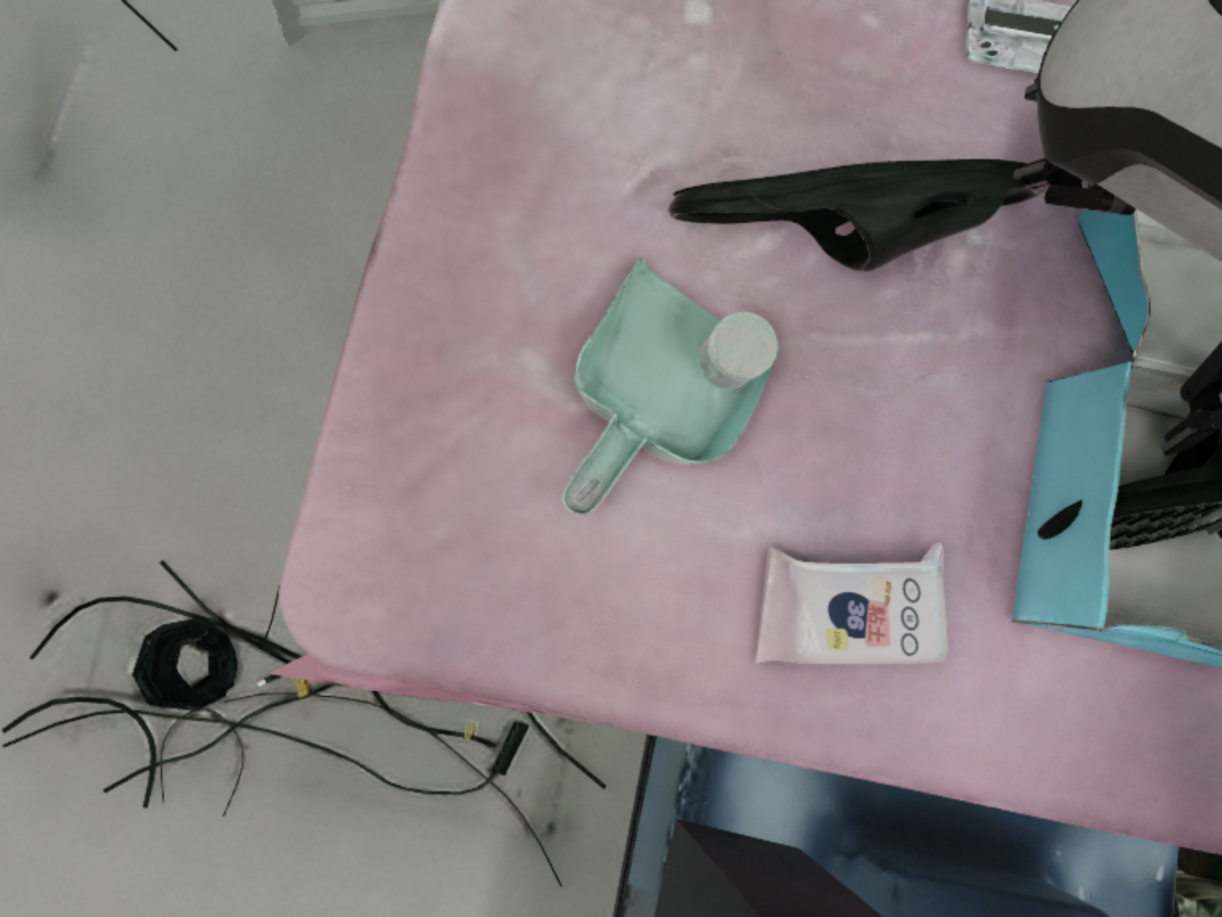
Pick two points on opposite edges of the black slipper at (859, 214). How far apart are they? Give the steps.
True size: about 8.4 cm
Edge pixels: (853, 164), (866, 272)
Apparent size = sqrt((866 - 853)^2 + (272 - 164)^2) = 109 px
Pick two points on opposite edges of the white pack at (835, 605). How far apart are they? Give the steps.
True size: about 13.2 cm
Edge pixels: (762, 608), (945, 602)
Apparent size = sqrt((945 - 762)^2 + (608 - 602)^2) = 183 px
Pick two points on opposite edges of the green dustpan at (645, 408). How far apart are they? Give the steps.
True size: about 12.7 cm
Edge pixels: (576, 365), (722, 456)
Apparent size = sqrt((722 - 576)^2 + (456 - 365)^2) = 172 px
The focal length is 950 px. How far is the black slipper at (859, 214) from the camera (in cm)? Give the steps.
Distance from the camera = focal length * true size / apparent size = 950 * 8.4 / 109 = 73.2 cm
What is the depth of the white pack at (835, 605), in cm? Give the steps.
Distance from the camera = focal length * true size / apparent size = 950 * 13.2 / 183 = 68.5 cm
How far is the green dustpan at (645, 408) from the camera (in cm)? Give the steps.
Distance from the camera = focal length * true size / apparent size = 950 * 12.7 / 172 = 70.1 cm
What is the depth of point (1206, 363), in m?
0.627
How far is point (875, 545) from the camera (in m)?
0.741
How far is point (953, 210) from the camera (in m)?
0.686
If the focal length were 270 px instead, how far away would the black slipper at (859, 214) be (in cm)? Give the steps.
Distance from the camera = focal length * true size / apparent size = 270 * 8.4 / 109 = 20.8 cm
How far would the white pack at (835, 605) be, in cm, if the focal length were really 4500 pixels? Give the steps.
Distance from the camera = focal length * true size / apparent size = 4500 * 13.2 / 183 = 324.6 cm
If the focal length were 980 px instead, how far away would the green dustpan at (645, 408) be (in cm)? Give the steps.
Distance from the camera = focal length * true size / apparent size = 980 * 12.7 / 172 = 72.4 cm
